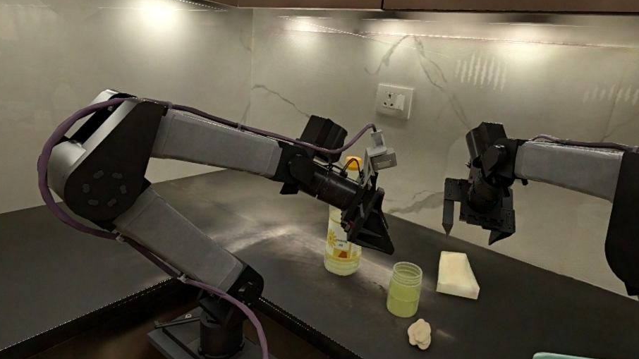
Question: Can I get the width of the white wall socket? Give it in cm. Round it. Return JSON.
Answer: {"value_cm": 9}

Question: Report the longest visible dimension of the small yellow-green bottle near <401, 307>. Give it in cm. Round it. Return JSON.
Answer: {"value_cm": 10}

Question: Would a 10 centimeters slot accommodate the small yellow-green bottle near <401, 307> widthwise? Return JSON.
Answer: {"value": true}

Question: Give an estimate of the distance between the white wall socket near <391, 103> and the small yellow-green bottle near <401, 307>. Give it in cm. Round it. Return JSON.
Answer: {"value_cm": 63}

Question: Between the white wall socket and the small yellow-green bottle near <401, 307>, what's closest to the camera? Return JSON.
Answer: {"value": "small yellow-green bottle"}

